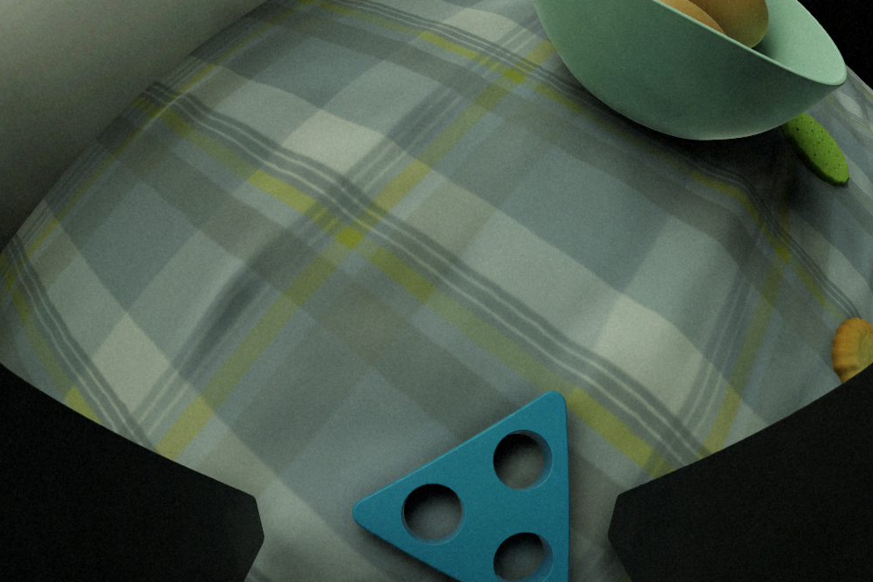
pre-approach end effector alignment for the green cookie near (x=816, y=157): right by 170 millimetres, then up by 105 millimetres
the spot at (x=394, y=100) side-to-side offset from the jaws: left by 13 millimetres
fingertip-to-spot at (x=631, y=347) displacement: right by 48 millimetres, then up by 30 millimetres, then forward by 26 millimetres
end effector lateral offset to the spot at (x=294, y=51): left by 56 millimetres
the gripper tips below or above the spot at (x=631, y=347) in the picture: below
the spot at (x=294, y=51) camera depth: 138 millimetres
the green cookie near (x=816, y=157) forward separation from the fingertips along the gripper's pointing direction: 66 millimetres
